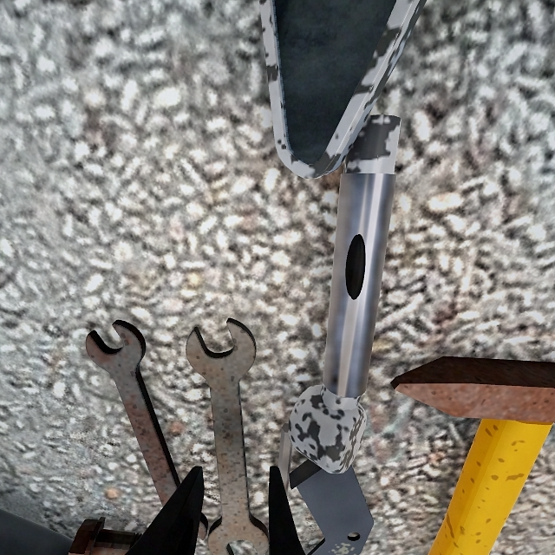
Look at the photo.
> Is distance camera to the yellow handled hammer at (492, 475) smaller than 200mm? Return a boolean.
True
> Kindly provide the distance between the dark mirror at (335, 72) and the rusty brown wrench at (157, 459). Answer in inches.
Best guess: 6.1in.
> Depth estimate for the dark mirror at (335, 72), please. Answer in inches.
About 2.6in from the camera.
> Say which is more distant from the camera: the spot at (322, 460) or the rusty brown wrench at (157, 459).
The rusty brown wrench at (157, 459), it's more distant.
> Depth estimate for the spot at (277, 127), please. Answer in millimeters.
About 79mm.
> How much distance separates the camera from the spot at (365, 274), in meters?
0.084m, roughly.
